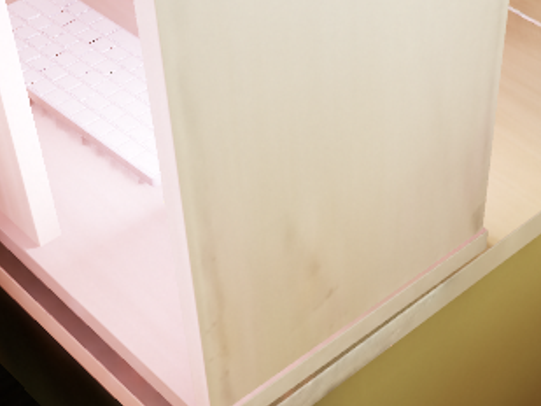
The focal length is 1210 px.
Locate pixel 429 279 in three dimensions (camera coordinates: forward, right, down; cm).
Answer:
(86.0, 11.4, 5.5)

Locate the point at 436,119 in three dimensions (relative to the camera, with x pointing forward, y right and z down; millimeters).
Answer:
(761, 105, -52)

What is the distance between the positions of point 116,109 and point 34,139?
0.163 meters

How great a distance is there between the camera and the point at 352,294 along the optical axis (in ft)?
2.639

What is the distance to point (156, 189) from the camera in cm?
92.9

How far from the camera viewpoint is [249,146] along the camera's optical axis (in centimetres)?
64.9

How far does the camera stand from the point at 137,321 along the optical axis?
0.833 m

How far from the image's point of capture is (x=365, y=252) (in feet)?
2.581

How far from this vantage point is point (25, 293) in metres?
0.885

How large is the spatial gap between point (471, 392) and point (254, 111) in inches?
20.29

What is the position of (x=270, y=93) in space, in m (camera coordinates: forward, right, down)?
(0.638, 0.000, -0.057)

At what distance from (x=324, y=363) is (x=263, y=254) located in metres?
0.142

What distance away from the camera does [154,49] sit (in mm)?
573

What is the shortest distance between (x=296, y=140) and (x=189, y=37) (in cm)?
11.9

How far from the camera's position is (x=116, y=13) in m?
1.102

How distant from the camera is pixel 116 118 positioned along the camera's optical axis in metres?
0.980
